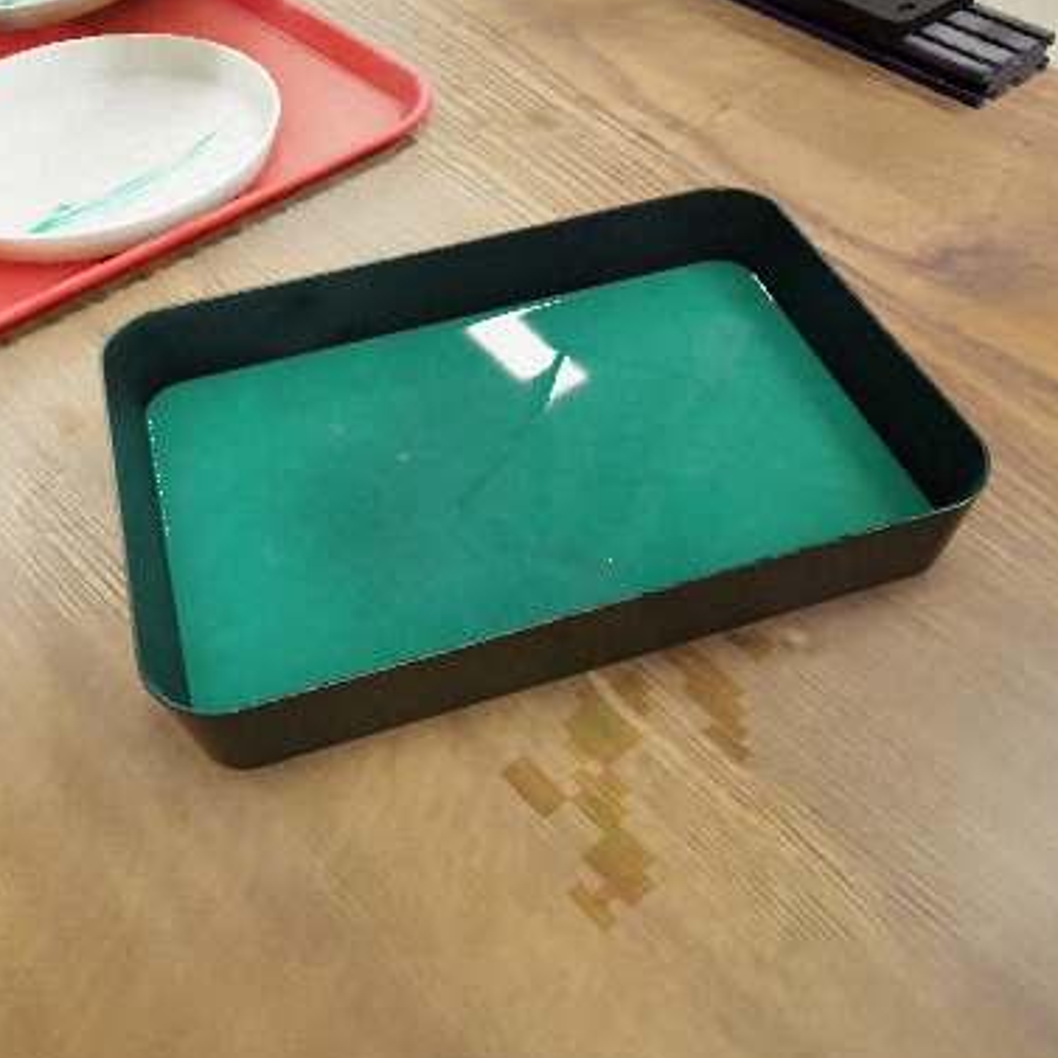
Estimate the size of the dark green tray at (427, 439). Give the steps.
Actual span: about 27.3 cm
Edges: (123, 562), (894, 337)
Apparent span = sqrt((894 - 123)^2 + (562 - 337)^2) = 803 px
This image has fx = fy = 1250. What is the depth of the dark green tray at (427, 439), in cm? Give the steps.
Distance from the camera = focal length * actual span / apparent span = 1250 * 27.3 / 803 = 42.5 cm
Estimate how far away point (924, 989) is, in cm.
32.0
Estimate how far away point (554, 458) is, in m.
0.442
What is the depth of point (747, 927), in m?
0.333
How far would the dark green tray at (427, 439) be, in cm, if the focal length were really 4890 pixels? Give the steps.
Distance from the camera = focal length * actual span / apparent span = 4890 * 27.3 / 803 = 166.2 cm
